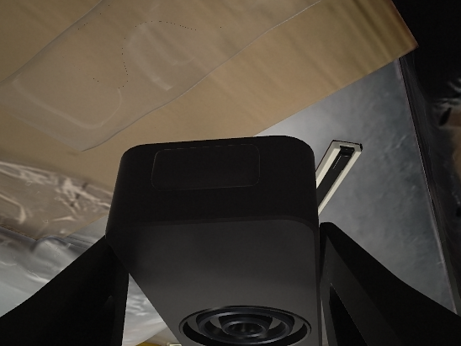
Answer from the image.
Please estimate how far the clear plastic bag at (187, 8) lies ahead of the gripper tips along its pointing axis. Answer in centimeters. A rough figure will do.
12 cm along the approach axis.
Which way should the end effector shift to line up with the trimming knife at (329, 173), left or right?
I'm going with right.
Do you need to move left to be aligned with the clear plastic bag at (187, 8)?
yes
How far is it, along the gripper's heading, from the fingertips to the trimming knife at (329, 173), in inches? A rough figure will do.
The trimming knife at (329, 173): 7 in.
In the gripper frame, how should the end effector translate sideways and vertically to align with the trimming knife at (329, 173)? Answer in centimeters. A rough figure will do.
Go 7 cm right and 10 cm down.
